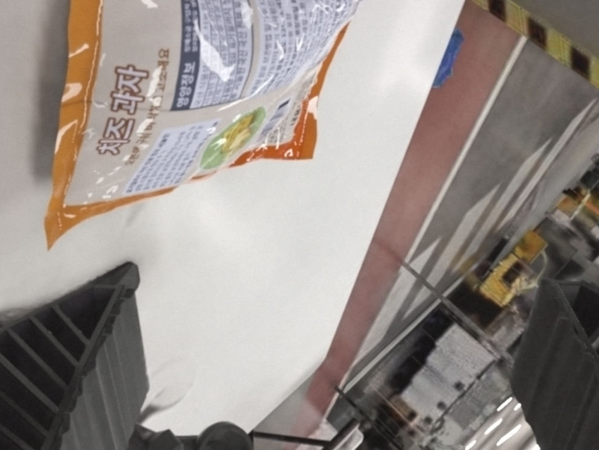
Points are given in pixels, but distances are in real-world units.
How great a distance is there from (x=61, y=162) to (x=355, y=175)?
18.33 inches

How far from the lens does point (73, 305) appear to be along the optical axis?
108mm

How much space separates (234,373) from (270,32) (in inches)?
26.94

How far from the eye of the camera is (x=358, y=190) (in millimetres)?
780

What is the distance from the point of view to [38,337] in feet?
0.338

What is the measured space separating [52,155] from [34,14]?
89 millimetres

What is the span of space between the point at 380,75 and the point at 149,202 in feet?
0.860

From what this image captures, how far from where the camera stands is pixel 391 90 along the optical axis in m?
0.645

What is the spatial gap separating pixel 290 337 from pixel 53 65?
762 millimetres

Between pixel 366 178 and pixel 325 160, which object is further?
pixel 366 178

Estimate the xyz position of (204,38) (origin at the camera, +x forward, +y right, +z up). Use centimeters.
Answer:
(29.2, -4.3, 8.4)

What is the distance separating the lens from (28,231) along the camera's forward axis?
1.256 feet

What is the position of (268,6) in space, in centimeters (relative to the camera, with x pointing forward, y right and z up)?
(31.1, -1.5, 10.4)

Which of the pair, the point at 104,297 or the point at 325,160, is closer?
the point at 104,297

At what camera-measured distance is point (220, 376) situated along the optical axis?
2.899ft

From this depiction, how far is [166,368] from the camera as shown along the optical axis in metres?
0.706

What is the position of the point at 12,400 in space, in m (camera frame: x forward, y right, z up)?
(0.089, -0.040, -0.024)

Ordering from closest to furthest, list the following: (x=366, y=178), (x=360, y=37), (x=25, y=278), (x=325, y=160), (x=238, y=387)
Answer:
(x=25, y=278) → (x=360, y=37) → (x=325, y=160) → (x=366, y=178) → (x=238, y=387)

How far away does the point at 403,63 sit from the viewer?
621 millimetres

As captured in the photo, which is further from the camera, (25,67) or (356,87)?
(356,87)

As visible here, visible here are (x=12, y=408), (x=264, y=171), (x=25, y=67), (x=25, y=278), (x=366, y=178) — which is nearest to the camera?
(x=12, y=408)

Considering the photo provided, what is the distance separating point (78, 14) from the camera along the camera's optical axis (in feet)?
0.866

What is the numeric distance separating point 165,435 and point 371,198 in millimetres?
472
